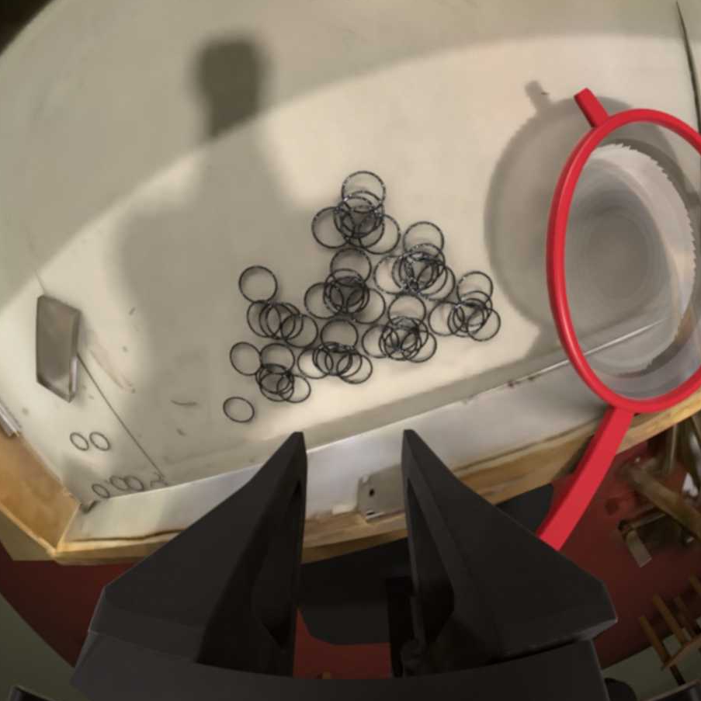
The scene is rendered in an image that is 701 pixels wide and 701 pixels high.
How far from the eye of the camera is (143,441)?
0.220 meters

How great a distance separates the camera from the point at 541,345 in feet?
0.607

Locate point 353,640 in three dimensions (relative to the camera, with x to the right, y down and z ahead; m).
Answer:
(0.006, 0.829, 0.819)

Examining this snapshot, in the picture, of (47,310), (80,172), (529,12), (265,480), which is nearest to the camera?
(265,480)

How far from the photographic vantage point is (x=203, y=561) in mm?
48

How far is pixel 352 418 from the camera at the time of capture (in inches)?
8.19

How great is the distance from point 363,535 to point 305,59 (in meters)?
0.223

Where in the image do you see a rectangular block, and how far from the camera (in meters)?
[60, 322], 0.165 meters

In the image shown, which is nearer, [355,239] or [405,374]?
[355,239]

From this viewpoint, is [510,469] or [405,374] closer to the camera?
[510,469]

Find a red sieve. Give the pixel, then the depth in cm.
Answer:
(648,236), 14.6 cm

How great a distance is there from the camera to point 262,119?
13.1 centimetres

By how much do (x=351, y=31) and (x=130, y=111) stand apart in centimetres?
10.4

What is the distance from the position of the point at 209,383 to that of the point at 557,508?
19.5 centimetres

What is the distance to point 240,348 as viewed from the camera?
185mm

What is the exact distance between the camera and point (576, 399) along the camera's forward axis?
6.44 inches

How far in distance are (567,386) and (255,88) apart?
0.209 m

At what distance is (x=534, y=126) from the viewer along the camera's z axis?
0.424 ft

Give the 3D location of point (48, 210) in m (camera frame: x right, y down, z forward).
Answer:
(-0.164, -0.077, 0.142)
